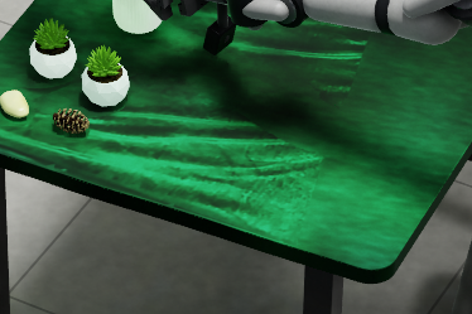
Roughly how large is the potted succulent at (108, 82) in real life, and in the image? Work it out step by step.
Physical size ≈ 7.0 cm
Edge pixels: (89, 58), (121, 100)
Size in pixels = √((121 - 89)² + (100 - 58)²) = 53 px
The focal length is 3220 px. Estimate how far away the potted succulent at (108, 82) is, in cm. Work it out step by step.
Distance from the camera = focal length × physical size / size in pixels = 3220 × 7.0 / 53 = 425.3 cm
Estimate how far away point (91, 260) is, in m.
5.172
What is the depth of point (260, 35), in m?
4.428
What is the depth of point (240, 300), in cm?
509.2
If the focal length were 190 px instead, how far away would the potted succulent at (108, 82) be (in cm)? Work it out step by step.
Distance from the camera = focal length × physical size / size in pixels = 190 × 7.0 / 53 = 25.1 cm
